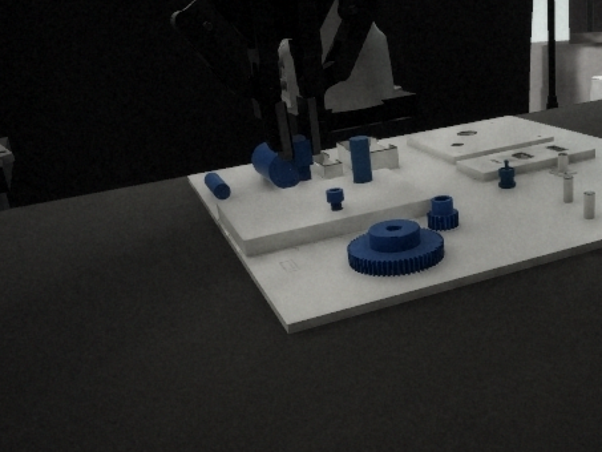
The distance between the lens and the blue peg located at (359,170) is 57 centimetres.
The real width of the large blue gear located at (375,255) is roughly 6 centimetres.
